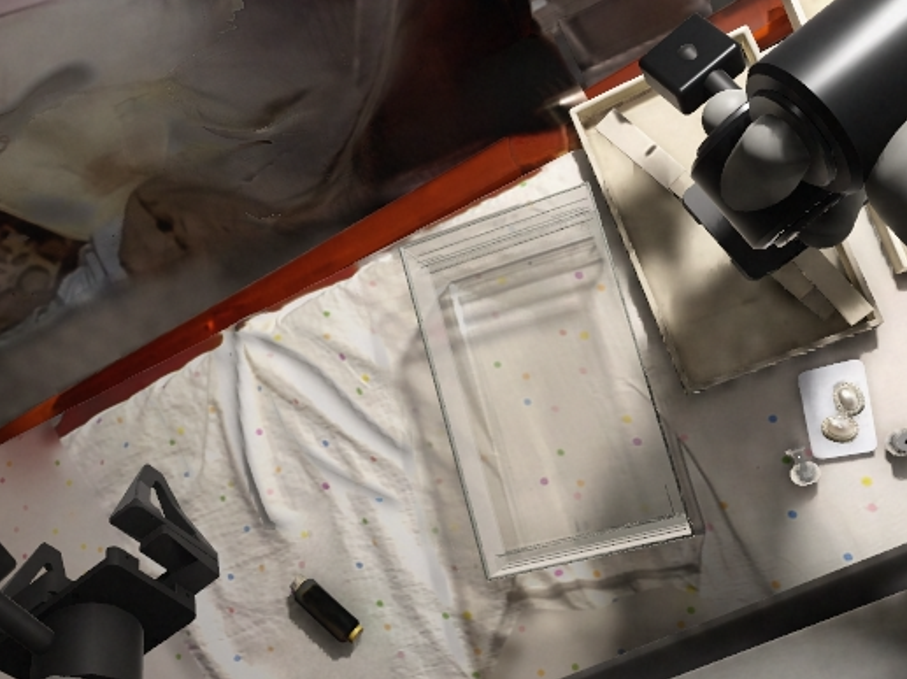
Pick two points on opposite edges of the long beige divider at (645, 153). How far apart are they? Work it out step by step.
True size ≈ 7.1 cm
Edges: (603, 117), (675, 178)
Apparent size = √((675 − 603)² + (178 − 117)²) = 94 px
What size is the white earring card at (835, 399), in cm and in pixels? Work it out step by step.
True size ≈ 6.2 cm
Edges: (829, 365), (845, 456)
Apparent size = √((845 − 829)² + (456 − 365)²) = 92 px
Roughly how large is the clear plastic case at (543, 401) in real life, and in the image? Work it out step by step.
True size ≈ 24.0 cm
Edges: (488, 216), (591, 559)
Apparent size = √((591 − 488)² + (559 − 216)²) = 358 px
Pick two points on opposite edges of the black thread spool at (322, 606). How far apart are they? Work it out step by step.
True size ≈ 6.8 cm
Edges: (294, 580), (357, 639)
Apparent size = √((357 − 294)² + (639 − 580)²) = 86 px
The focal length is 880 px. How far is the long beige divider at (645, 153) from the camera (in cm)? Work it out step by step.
Distance from the camera = focal length × true size / apparent size = 880 × 7.1 / 94 = 66.5 cm
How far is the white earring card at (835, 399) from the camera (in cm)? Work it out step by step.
Distance from the camera = focal length × true size / apparent size = 880 × 6.2 / 92 = 59.3 cm
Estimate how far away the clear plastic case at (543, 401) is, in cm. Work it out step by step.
Distance from the camera = focal length × true size / apparent size = 880 × 24.0 / 358 = 59.0 cm
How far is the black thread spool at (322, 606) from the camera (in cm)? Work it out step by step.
Distance from the camera = focal length × true size / apparent size = 880 × 6.8 / 86 = 69.6 cm
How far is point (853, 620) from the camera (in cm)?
44.5
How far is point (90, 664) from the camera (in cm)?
43.3
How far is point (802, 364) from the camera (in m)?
0.605
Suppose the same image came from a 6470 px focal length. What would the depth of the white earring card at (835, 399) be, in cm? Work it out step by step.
Distance from the camera = focal length × true size / apparent size = 6470 × 6.2 / 92 = 436.0 cm
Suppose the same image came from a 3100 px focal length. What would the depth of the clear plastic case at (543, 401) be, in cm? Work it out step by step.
Distance from the camera = focal length × true size / apparent size = 3100 × 24.0 / 358 = 207.8 cm
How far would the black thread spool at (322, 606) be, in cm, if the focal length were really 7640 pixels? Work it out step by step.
Distance from the camera = focal length × true size / apparent size = 7640 × 6.8 / 86 = 604.1 cm
